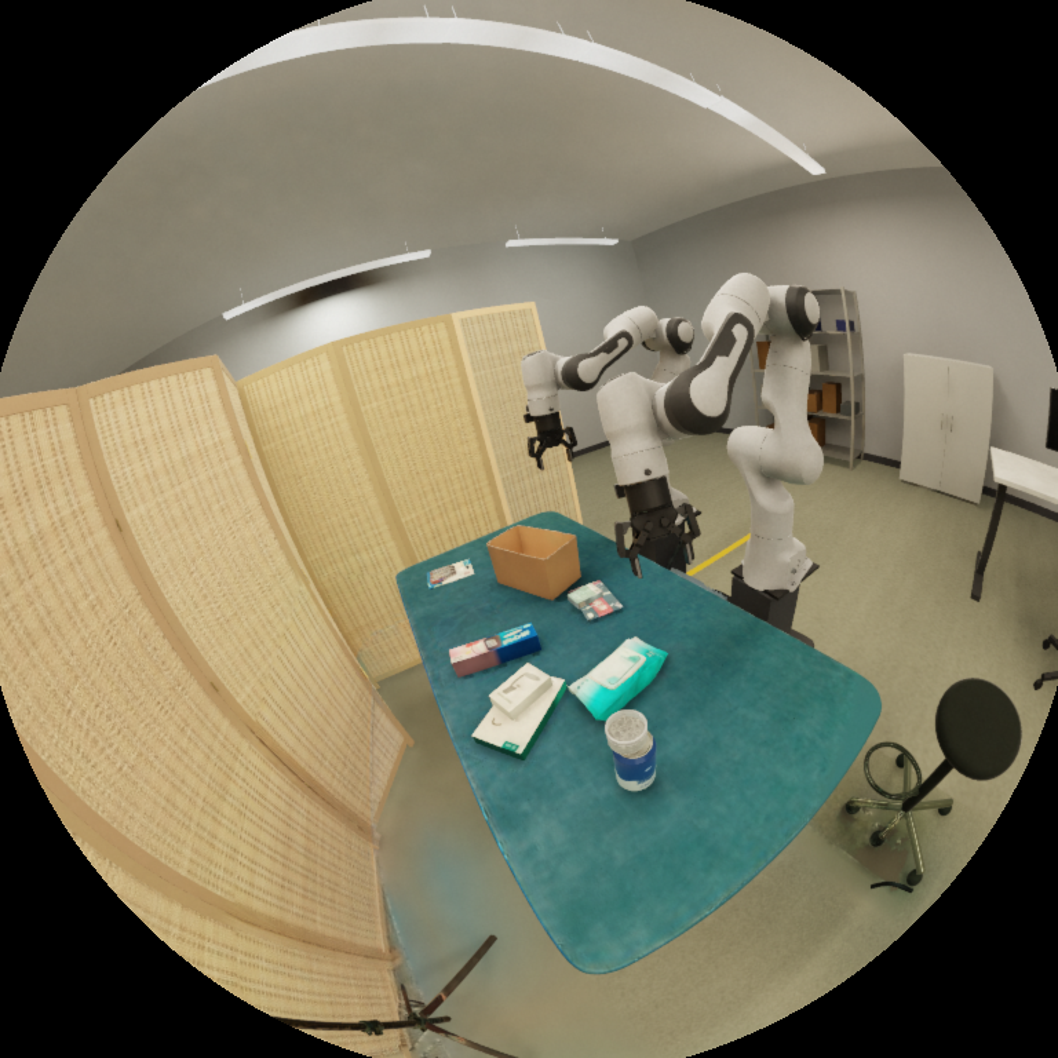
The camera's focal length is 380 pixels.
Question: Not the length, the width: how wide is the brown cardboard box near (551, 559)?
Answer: 26.3 cm

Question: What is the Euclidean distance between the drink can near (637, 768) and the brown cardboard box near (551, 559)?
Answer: 59.0 cm

